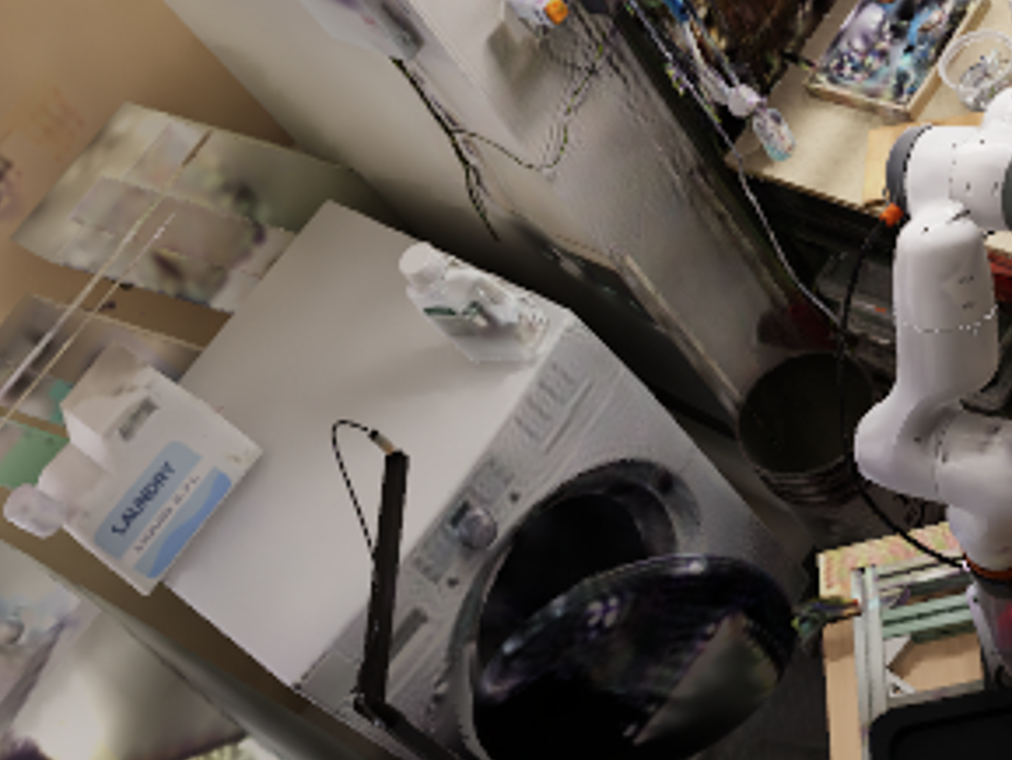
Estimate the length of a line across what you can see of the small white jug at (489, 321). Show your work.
Real size ≈ 23.8 cm
Edges: (406, 278), (545, 351)
Size in pixels = sqrt((545 - 406)^2 + (351 - 278)^2) = 157 px
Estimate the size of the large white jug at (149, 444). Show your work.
Real size ≈ 26.3 cm
Edges: (83, 542), (186, 392)
Size in pixels = sqrt((186 - 83)^2 + (542 - 392)^2) = 182 px
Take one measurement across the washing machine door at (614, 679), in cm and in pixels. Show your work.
Real size ≈ 52.1 cm
Edges: (483, 745), (787, 594)
Size in pixels = sqrt((787 - 483)^2 + (745 - 594)^2) = 339 px
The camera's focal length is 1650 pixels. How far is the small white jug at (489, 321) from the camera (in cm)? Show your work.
Distance = focal length * real size / size in pixels = 1650 * 23.8 / 157 = 250.1 cm
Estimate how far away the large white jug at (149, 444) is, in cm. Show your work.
Distance = focal length * real size / size in pixels = 1650 * 26.3 / 182 = 238.4 cm
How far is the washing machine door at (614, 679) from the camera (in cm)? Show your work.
Distance = focal length * real size / size in pixels = 1650 * 52.1 / 339 = 253.6 cm
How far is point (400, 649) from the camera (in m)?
2.428
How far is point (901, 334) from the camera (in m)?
1.818
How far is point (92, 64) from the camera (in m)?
2.767
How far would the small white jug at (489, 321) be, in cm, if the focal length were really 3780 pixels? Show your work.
Distance = focal length * real size / size in pixels = 3780 * 23.8 / 157 = 573.0 cm
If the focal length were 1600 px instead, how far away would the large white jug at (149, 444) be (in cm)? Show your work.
Distance = focal length * real size / size in pixels = 1600 * 26.3 / 182 = 231.2 cm
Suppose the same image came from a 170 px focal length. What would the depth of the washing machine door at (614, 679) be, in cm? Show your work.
Distance = focal length * real size / size in pixels = 170 * 52.1 / 339 = 26.1 cm
